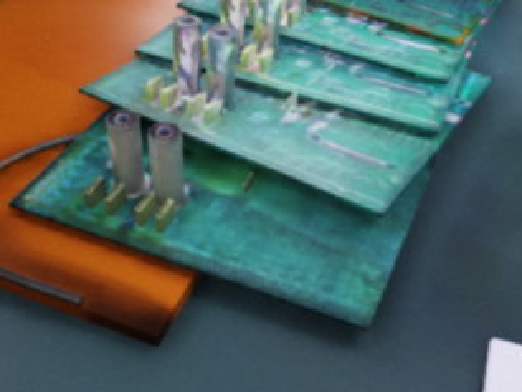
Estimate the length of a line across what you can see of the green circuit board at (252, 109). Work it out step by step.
Actual span ≈ 13.5 cm
Opposite edges: (97, 78), (440, 147)
Span in the image = sqrt((440 - 97)^2 + (147 - 78)^2) = 350 px
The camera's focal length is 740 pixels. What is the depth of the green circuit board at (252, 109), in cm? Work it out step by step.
Distance = focal length * actual span / span in the image = 740 * 13.5 / 350 = 28.5 cm
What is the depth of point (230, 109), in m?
0.280
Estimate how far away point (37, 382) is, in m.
0.211
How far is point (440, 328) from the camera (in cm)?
23.4
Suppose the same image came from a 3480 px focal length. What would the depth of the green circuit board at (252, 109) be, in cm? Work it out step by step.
Distance = focal length * actual span / span in the image = 3480 * 13.5 / 350 = 134.2 cm
